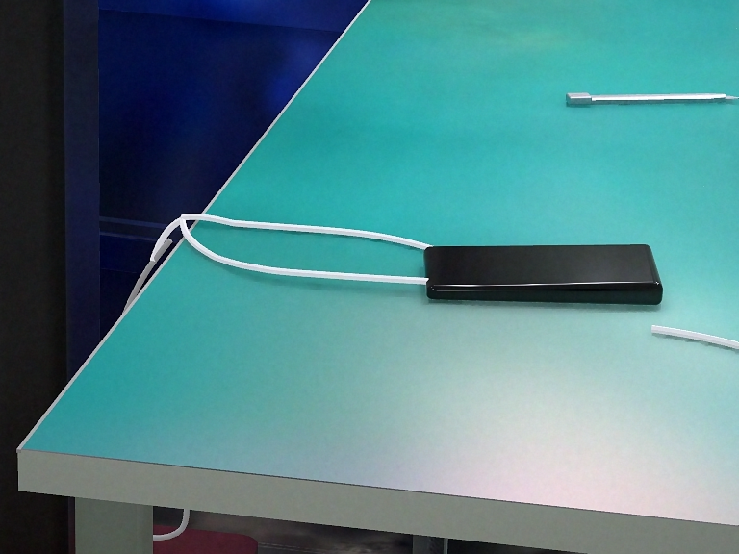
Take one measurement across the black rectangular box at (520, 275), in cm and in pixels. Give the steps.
Actual size ~ 15.7 cm
Endpoints: (424, 275), (659, 275)
Size in the image = 659 - 424 = 235 px
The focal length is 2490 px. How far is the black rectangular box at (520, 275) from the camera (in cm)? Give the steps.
Distance = focal length * actual size / size in the image = 2490 * 15.7 / 235 = 166.4 cm
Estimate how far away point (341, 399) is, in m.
1.501
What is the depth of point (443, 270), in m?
1.683
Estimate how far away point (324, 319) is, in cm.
162.5
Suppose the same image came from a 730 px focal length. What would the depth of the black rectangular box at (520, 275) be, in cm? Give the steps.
Distance = focal length * actual size / size in the image = 730 * 15.7 / 235 = 48.8 cm
